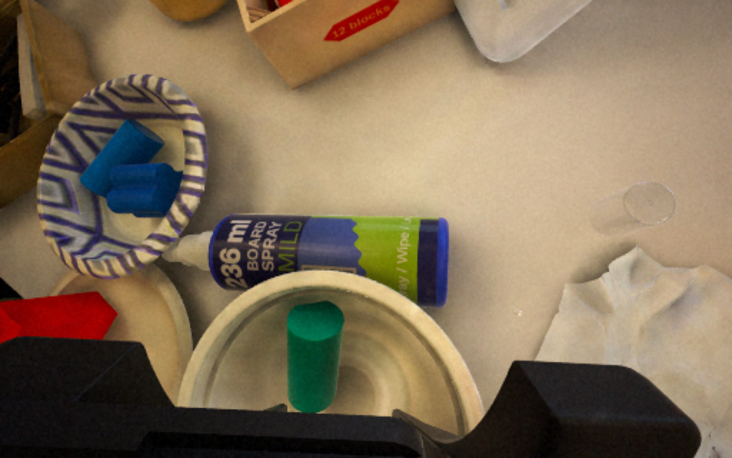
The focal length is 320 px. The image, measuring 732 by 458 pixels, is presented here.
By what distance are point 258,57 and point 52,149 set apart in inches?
6.73

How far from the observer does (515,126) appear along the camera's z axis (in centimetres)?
20.6

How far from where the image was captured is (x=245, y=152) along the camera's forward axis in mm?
250

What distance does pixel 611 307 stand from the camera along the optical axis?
0.17 metres

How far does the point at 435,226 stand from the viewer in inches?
6.49

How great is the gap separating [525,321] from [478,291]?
31 mm

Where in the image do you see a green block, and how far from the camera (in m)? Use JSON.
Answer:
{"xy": [312, 335], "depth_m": 0.155}

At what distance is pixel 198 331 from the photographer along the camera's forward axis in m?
0.24

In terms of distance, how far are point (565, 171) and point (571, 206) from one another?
2.2cm

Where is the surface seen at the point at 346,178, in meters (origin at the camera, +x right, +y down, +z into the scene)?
(-0.014, -0.036, 0.227)

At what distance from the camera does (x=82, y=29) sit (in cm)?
31.3

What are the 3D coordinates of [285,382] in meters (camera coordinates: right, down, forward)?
(-0.053, 0.101, 0.210)

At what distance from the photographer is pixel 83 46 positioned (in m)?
0.30

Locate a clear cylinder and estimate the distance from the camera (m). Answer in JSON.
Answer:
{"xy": [632, 206], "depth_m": 0.153}

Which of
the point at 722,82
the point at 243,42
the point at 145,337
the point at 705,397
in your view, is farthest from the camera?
the point at 243,42

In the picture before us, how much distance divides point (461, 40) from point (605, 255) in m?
0.17

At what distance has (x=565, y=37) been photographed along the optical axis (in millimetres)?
207

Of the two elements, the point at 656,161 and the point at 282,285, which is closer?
the point at 282,285
